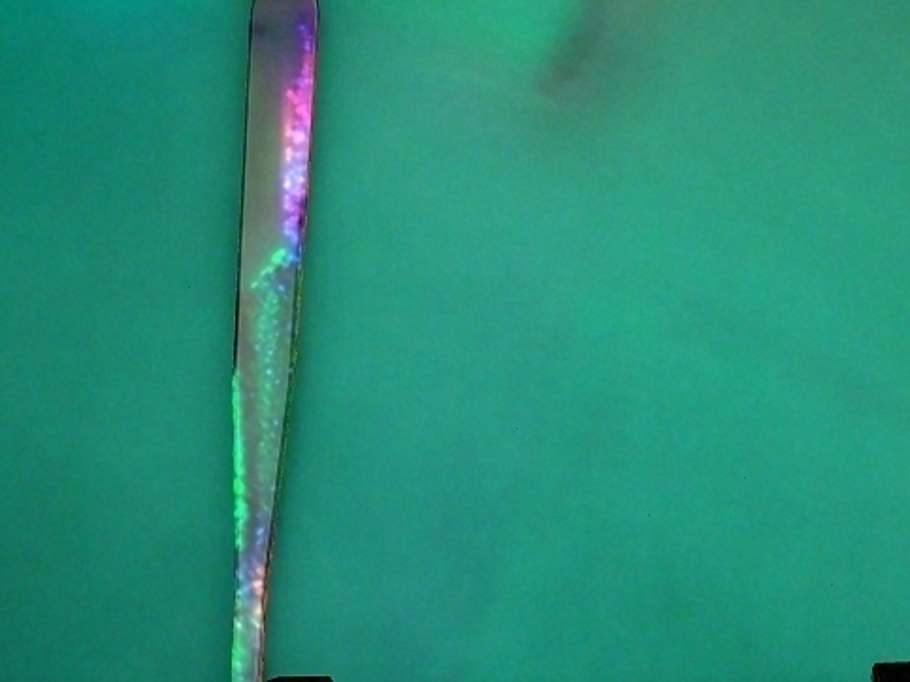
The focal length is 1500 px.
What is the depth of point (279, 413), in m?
0.266
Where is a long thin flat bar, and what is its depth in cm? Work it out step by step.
Location: (277, 0)
Endpoints: (235, 324), (297, 327)
Span in pixels = √((297 − 235)² + (327 − 324)²) = 62 px
True span ≈ 1.1 cm
Distance from the camera = focal length × true span / span in pixels = 1500 × 1.1 / 62 = 26.6 cm
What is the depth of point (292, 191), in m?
0.274
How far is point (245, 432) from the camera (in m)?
0.266
